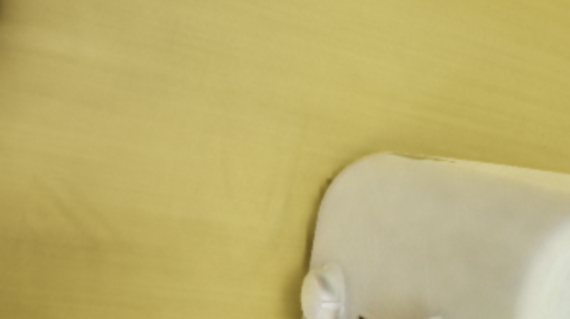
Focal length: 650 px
In the real scene, point 147,203 and point 14,50 are separated by 87 millimeters, point to point.
The estimated distance from point 290,170 to point 409,257 is 102 millimeters.
The camera sees point 15,132 at a depth of 284 millimeters.
The photo places point 14,50 at a depth of 279 millimeters.
Between point 284,114 and point 409,257, the one that comes first in depth is point 409,257.
